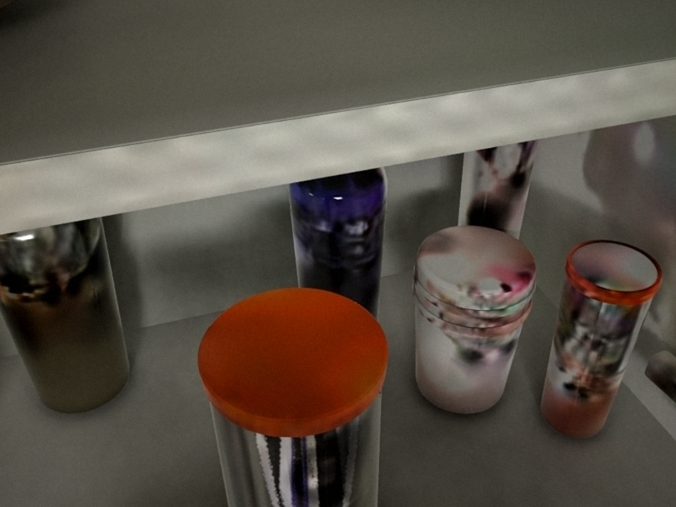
Prompt: What's the camera depth reading for the cup near x=480, y=325?
Response: 0.368 meters.

Prompt: Is the spot at pixel x=460, y=367 nearer to the point the photo was taken from than the orange canister lid near x=333, y=339? True or false?
Response: false

Prompt: Tell me: the spot at pixel x=113, y=259 or the spot at pixel x=278, y=451, which is nearer the camera?
Response: It's the spot at pixel x=278, y=451.

Prompt: Give me the range from the camera to the spot at pixel x=9, y=408.
Response: Estimated at 0.424 meters.

Prompt: is the spot at pixel x=358, y=83 nearer to camera compared to the spot at pixel x=347, y=239
True or false?
Response: true

Prompt: Say the depth of the spot at pixel x=136, y=481.
Response: Estimated at 0.381 meters.

